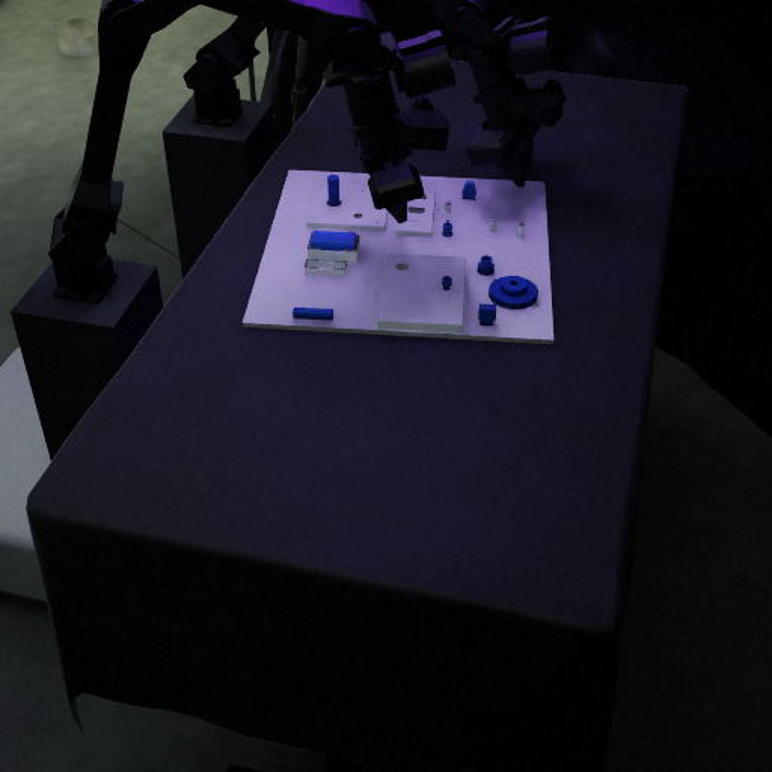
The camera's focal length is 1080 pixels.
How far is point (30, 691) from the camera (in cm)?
180.5
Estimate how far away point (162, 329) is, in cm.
134.1
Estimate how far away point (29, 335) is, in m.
1.39
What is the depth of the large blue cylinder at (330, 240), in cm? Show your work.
Actual size ≈ 6.1 cm
Endpoints: (310, 240), (356, 242)
Size in pixels = sqrt((356 - 310)^2 + (242 - 240)^2) = 46 px
Distance from the camera = focal length * actual size / size in pixels = 1080 * 6.1 / 46 = 143.2 cm
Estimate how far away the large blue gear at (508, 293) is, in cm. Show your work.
Actual size ≈ 6.3 cm
Endpoints: (488, 293), (538, 293)
Size in pixels = 538 - 488 = 50 px
Distance from the camera = focal length * actual size / size in pixels = 1080 * 6.3 / 50 = 136.1 cm
